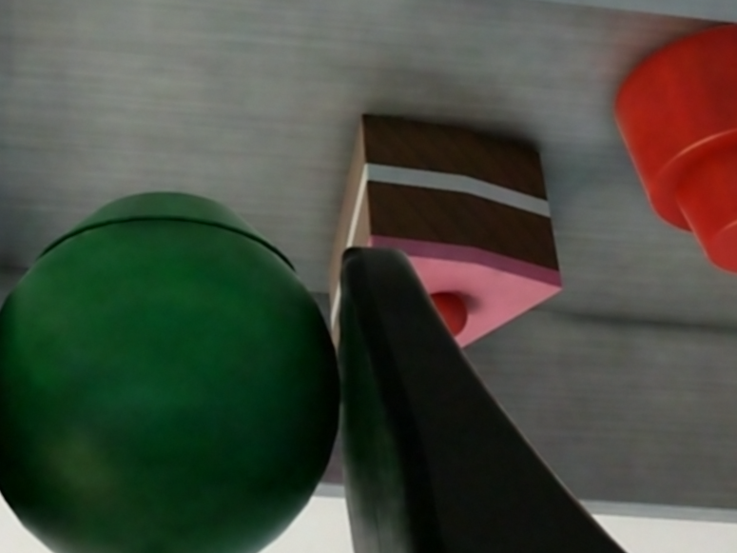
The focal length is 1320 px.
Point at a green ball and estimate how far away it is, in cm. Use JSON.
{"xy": [213, 380], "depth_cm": 10.9}
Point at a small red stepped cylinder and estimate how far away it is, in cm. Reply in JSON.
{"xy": [696, 150], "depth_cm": 18.9}
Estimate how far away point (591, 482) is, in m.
0.238
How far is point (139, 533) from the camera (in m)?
0.109
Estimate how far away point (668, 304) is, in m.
0.257
